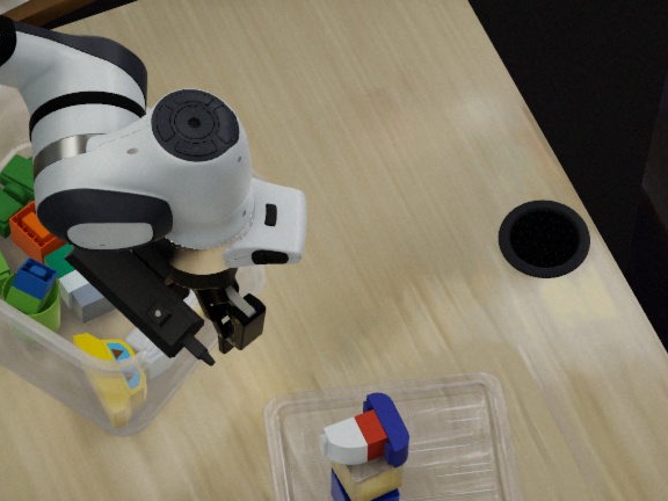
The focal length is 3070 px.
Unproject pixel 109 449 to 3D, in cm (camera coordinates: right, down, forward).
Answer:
(-21.3, 18.9, 292.0)

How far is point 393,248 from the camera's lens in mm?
3045

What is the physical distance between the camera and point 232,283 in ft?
8.771

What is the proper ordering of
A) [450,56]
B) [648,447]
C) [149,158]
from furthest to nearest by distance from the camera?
[450,56]
[648,447]
[149,158]

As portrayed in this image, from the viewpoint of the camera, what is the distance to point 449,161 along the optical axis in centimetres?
310.2

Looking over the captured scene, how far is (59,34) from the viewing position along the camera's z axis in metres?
2.533

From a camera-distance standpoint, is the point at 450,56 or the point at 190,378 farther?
the point at 450,56

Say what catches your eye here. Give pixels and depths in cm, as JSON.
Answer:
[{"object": "toy brick boat", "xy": [387, 420], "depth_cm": 278.2}, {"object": "white sail brick", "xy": [351, 447], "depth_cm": 276.7}, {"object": "natural wood block", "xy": [354, 477], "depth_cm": 278.7}, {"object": "blue block", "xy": [28, 281], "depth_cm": 292.1}]

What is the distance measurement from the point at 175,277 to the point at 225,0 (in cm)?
62.7

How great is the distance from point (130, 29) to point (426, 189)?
0.362m

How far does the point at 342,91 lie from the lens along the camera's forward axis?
3.147 metres

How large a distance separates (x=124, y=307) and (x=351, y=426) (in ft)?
0.937

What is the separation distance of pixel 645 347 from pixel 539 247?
0.151 m

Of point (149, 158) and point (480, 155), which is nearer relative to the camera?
point (149, 158)

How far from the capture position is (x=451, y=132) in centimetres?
312.1

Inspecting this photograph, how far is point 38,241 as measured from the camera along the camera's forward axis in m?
3.012

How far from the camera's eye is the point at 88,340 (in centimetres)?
294.5

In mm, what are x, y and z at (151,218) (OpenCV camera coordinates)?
(-148, -26, 2495)
